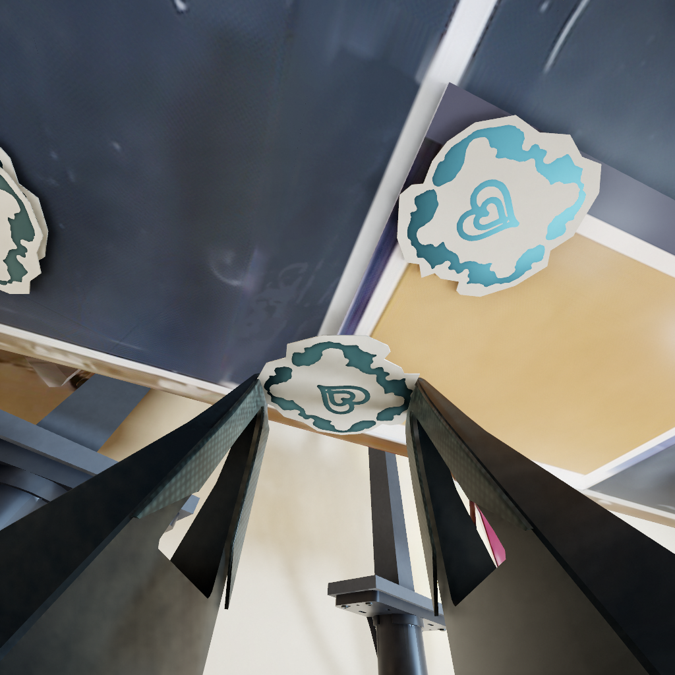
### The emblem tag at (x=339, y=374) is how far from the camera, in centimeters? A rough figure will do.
Approximately 9 centimeters.

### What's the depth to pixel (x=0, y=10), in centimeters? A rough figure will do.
7 centimeters from the camera.

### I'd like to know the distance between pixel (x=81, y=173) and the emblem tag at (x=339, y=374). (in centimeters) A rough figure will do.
About 11 centimeters, straight-line.

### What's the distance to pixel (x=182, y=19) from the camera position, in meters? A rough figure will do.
Its depth is about 0.07 meters.

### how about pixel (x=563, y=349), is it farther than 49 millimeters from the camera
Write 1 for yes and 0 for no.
1

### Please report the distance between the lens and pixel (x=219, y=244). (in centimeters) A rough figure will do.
10 centimeters from the camera.

